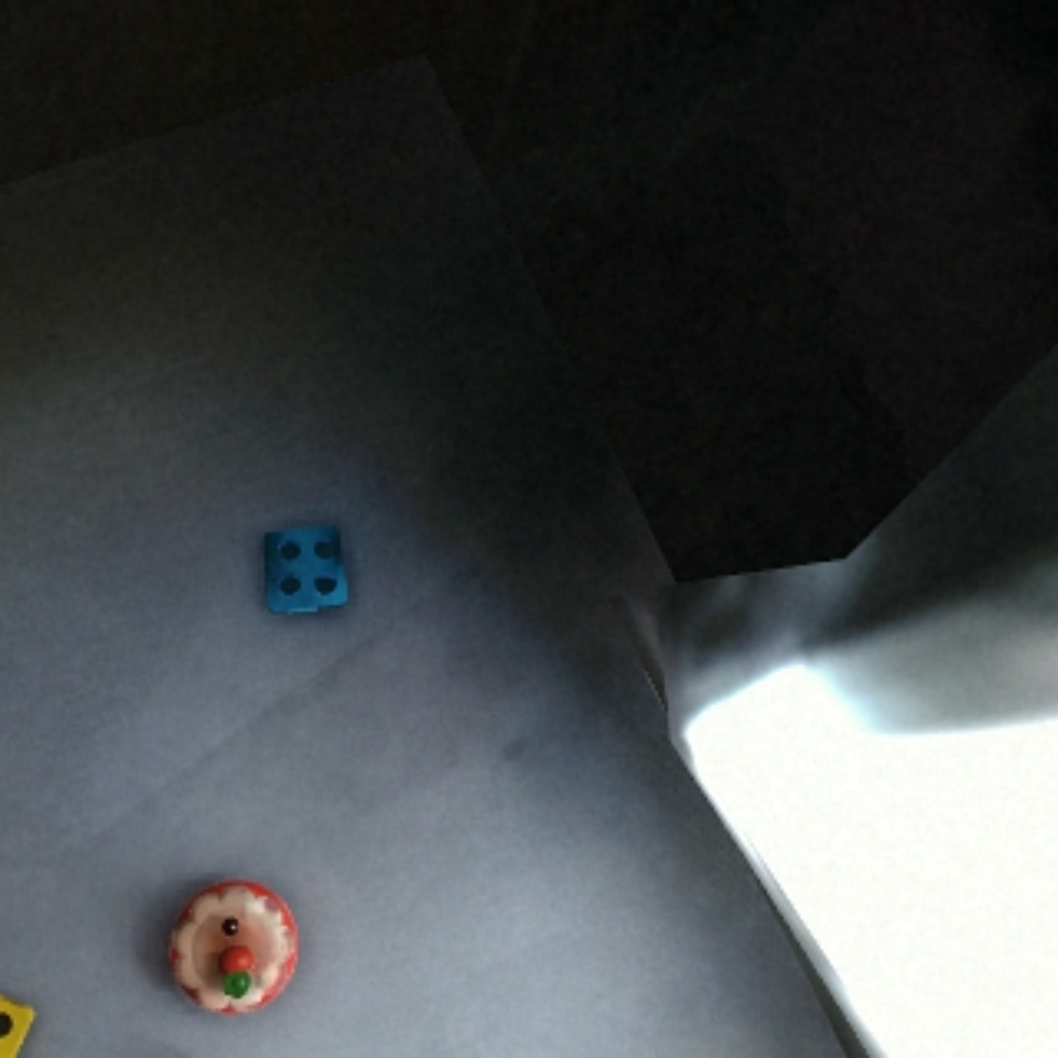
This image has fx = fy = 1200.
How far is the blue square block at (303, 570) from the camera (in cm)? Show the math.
True size: about 4.6 cm
Edge pixels: (299, 529), (308, 610)
Size in the image = sqrt((308 - 299)^2 + (610 - 529)^2) = 81 px
Distance from the camera = focal length * true size / size in the image = 1200 * 4.6 / 81 = 68.1 cm
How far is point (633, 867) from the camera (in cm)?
65.0
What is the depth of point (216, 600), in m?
0.671
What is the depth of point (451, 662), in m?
0.671
